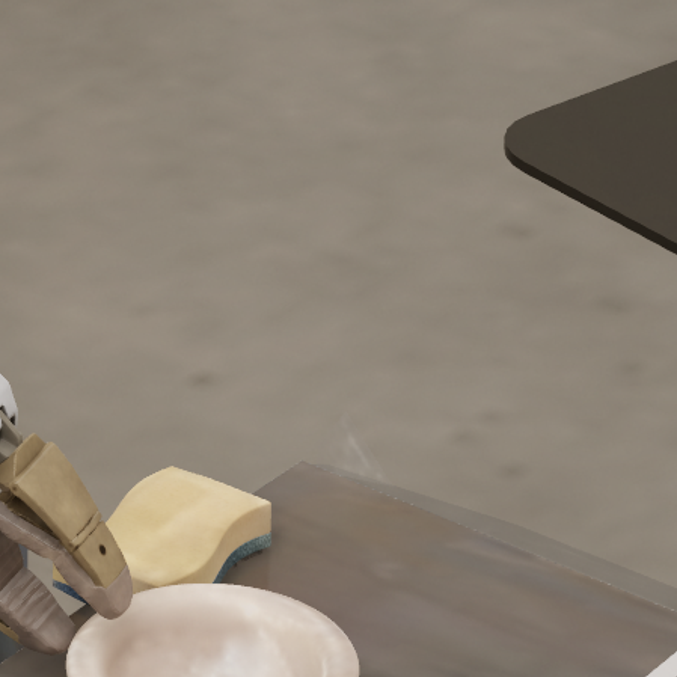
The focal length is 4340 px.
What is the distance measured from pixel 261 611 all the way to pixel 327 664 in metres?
0.061

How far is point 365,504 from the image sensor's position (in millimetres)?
2467

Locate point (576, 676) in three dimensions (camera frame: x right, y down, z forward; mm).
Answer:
(128, 181, 2322)

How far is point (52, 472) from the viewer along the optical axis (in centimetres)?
223.0

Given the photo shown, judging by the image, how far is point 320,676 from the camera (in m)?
2.251

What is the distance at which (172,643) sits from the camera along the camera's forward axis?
2.292 metres

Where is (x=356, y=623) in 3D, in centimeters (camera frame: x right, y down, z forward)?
(1.0, 15.5, 235.8)

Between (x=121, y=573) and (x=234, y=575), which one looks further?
(x=234, y=575)

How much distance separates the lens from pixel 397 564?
2412 mm

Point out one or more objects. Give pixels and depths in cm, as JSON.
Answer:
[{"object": "white bowl", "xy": [205, 676], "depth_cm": 229.5}]

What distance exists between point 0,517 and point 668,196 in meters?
0.784

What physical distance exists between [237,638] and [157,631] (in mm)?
43

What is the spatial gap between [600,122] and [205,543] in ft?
2.293

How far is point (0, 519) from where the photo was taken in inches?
87.44

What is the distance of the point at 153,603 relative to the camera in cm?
228.6

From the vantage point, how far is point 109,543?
224.2 cm

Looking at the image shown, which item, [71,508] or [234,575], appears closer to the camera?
[71,508]
